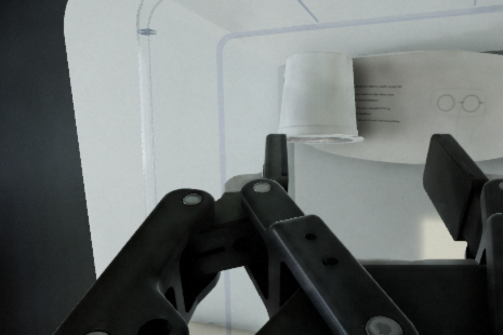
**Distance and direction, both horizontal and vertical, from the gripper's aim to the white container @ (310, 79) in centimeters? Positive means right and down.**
-1.0, -0.5

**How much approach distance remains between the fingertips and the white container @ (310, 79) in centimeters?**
7.9

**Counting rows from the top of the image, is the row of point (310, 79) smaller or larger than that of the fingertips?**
smaller

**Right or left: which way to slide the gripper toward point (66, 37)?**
left

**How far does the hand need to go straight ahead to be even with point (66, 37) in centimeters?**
21.1

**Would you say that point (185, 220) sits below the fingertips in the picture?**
yes

